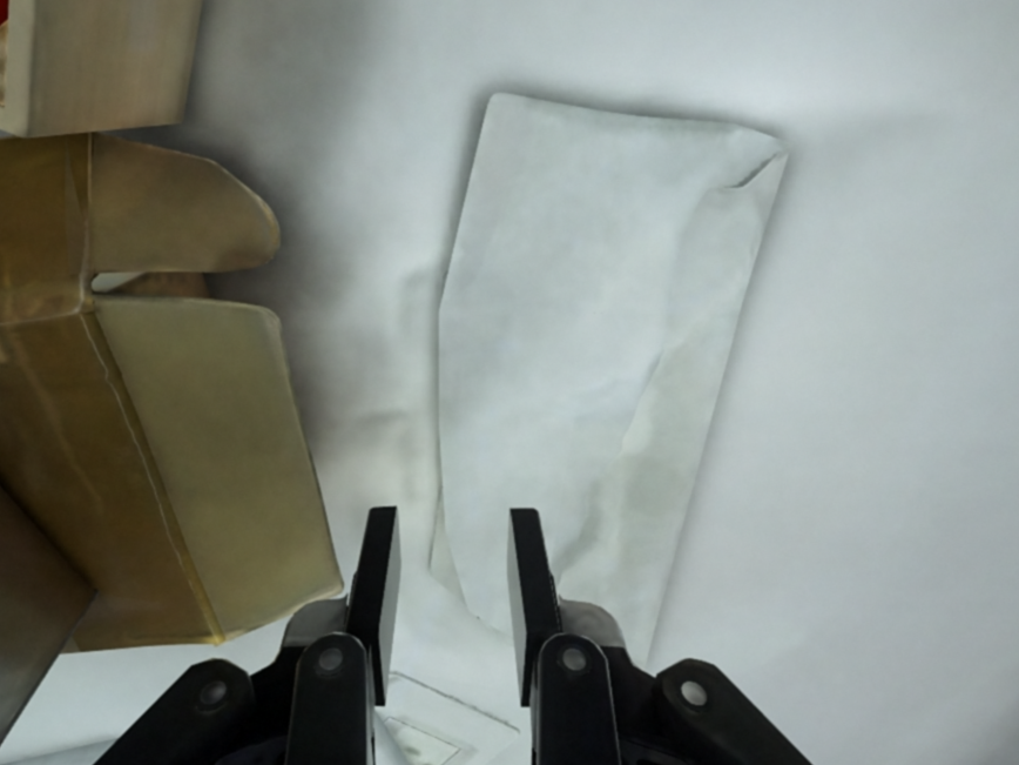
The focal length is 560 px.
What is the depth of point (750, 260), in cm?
16.6
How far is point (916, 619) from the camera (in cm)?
23.3
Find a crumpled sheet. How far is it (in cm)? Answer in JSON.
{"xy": [537, 353], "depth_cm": 17.9}
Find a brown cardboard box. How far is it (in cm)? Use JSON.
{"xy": [143, 366], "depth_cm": 13.4}
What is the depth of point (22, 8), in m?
0.093
